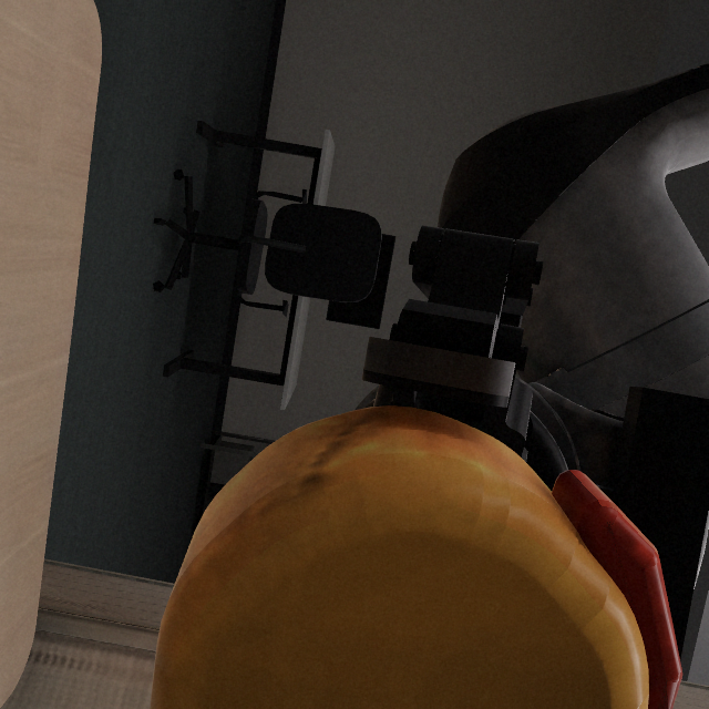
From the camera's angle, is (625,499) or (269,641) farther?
(625,499)

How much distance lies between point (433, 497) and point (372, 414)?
1.00 inches

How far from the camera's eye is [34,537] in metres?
0.792

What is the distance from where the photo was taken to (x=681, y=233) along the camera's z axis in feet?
1.089

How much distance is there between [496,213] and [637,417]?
12.2cm

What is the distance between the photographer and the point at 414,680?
0.096 metres

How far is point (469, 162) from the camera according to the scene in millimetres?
345

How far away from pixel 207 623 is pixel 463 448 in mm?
40

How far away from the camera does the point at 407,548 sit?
0.309ft

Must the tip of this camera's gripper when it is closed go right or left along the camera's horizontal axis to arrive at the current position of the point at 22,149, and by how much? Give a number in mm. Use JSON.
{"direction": "left", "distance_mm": 262}

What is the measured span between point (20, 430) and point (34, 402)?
0.033 meters

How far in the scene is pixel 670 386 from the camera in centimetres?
31.1

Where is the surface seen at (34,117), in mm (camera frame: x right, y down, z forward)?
(-258, -191, 630)

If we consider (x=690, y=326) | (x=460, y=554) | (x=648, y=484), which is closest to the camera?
(x=460, y=554)

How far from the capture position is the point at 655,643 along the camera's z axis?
0.102 metres

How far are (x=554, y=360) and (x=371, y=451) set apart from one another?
0.798 feet

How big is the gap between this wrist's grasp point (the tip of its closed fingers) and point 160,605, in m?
1.110

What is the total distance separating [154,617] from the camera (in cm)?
101.2

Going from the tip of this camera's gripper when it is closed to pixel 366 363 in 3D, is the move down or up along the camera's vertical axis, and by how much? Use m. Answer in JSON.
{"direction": "up", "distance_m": 0.037}

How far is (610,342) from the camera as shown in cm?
31.6

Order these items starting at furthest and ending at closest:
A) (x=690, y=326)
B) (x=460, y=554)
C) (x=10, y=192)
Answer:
(x=10, y=192) → (x=690, y=326) → (x=460, y=554)

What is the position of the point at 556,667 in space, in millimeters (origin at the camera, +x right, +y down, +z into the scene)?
(25, 39, 96)

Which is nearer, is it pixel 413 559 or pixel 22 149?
pixel 413 559

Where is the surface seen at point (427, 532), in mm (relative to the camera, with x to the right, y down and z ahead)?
(9, 21, 94)

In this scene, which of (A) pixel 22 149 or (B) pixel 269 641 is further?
(A) pixel 22 149

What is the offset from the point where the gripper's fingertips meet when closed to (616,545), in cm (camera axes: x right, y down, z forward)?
(3.4, -1.4, 0.2)
